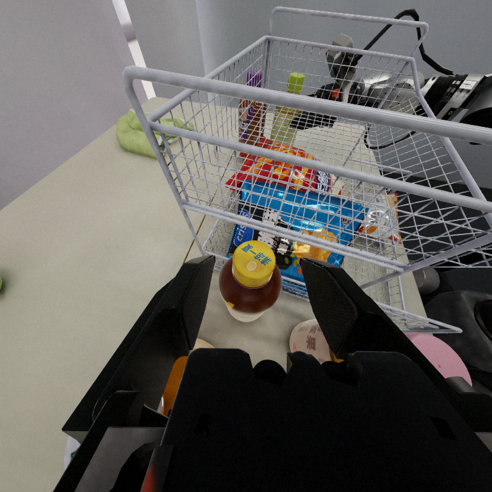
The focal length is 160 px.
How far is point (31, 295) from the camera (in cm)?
24.0
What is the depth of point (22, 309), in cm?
23.0
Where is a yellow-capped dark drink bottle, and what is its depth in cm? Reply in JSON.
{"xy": [244, 310], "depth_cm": 12.6}
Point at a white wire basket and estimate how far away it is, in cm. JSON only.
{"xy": [251, 93], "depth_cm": 5.7}
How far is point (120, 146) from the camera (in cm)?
43.0
